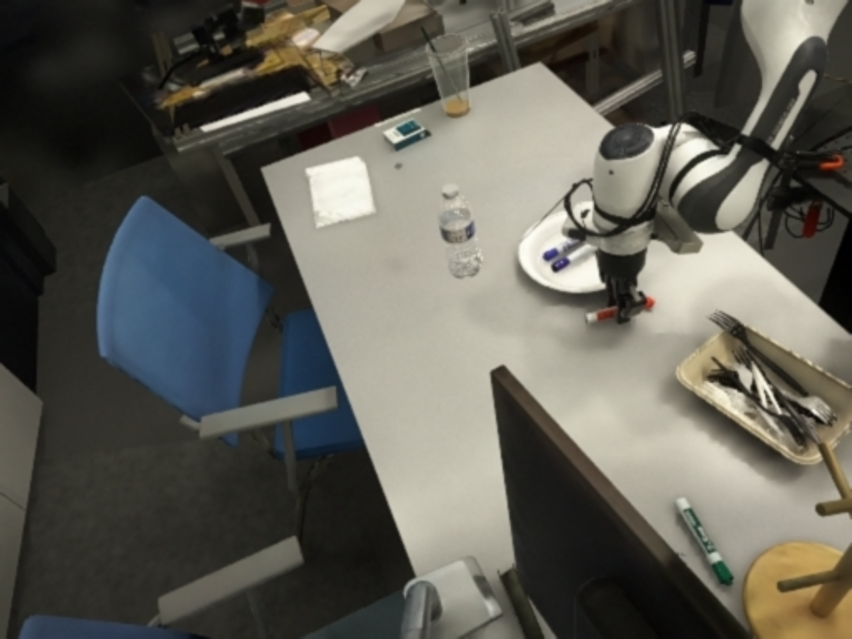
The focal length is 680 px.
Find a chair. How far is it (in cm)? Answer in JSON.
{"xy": [210, 302], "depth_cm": 151.1}
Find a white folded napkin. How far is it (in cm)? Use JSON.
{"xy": [351, 188], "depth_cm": 154.2}
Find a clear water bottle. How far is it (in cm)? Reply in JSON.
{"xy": [456, 250], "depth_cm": 123.8}
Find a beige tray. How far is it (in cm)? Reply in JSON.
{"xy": [699, 361], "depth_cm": 104.9}
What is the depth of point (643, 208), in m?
0.937
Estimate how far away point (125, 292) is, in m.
1.290
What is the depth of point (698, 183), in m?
0.890
